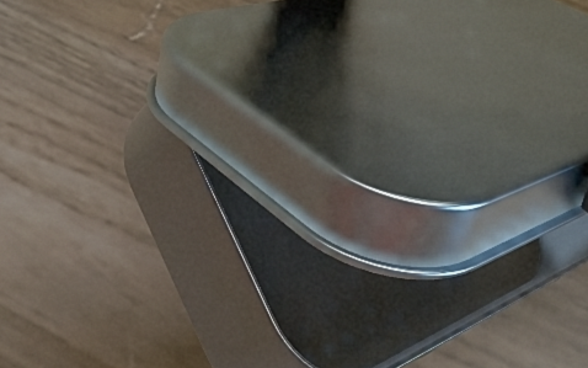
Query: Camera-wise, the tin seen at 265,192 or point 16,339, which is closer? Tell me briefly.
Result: The tin seen at 265,192, by the look of it.
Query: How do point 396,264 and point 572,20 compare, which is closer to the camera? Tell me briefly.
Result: The closer one is point 396,264.
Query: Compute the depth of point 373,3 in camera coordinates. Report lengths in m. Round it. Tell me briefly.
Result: I'd estimate 0.16 m.
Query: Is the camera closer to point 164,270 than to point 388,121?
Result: No
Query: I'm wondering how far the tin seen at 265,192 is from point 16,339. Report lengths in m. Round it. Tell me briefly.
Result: roughly 0.14 m
